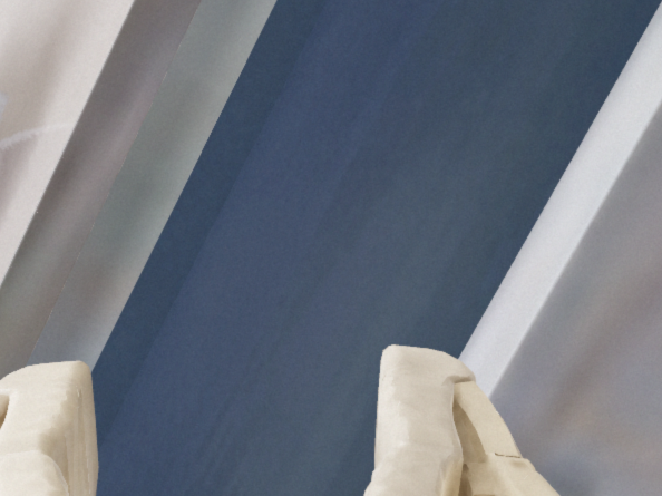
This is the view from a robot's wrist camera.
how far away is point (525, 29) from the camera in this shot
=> 48.3 centimeters
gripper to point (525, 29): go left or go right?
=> Right
